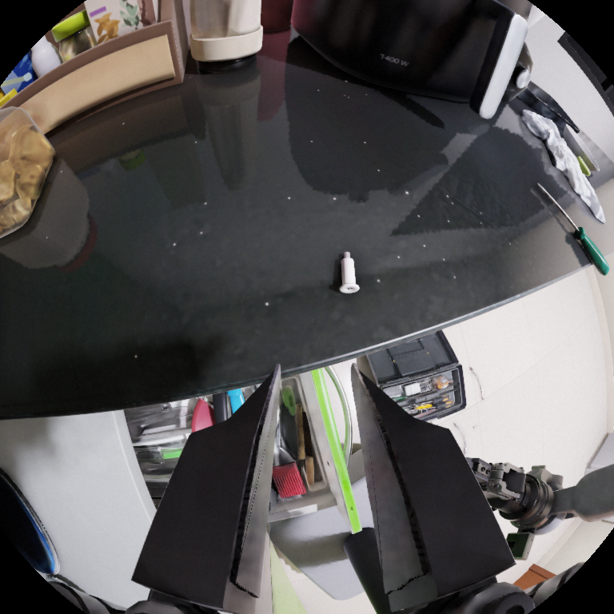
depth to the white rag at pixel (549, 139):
10.3 in
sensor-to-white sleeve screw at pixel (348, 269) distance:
5.6 in
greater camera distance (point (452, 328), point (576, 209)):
point (452, 328)
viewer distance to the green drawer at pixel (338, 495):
11.2 in
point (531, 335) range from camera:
46.1 in
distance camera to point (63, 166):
5.5 in
